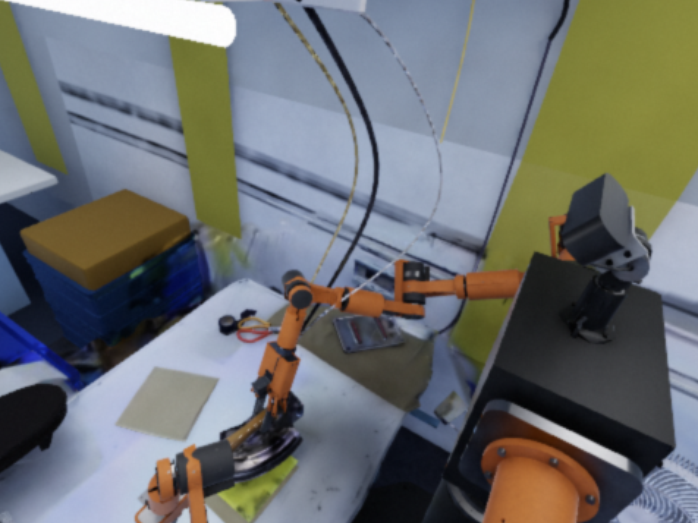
Tell me if the brown mat at pixel (383, 374) is nearer to the camera than 10 ft.
1. Yes
2. No
Answer:
1
Could you estimate how far the metal iron rest plate at pixel (354, 328) is from the camera?
1. 9 ft
2. 17 ft
3. 2 ft
4. 4 ft
Answer:
4
What distance separates the metal iron rest plate at pixel (354, 328) from the spot at (154, 235)?
1. 4 ft
2. 2 ft
3. 1 ft
Answer:
1
Assess if the spot at (179, 107) is at a larger distance from the camera than the spot at (393, 107).
1. Yes
2. No
Answer:
1
In this picture, how far from the camera is the spot at (197, 194)?
1. 17 ft
2. 10 ft
3. 6 ft
Answer:
3
Which one is less deep in the scene, the spot at (154, 235) or the spot at (468, 176)?
1. the spot at (154, 235)
2. the spot at (468, 176)
Answer:
2
Give me the range from the camera to the spot at (160, 56). No need to be exact.
Answer:
5 ft
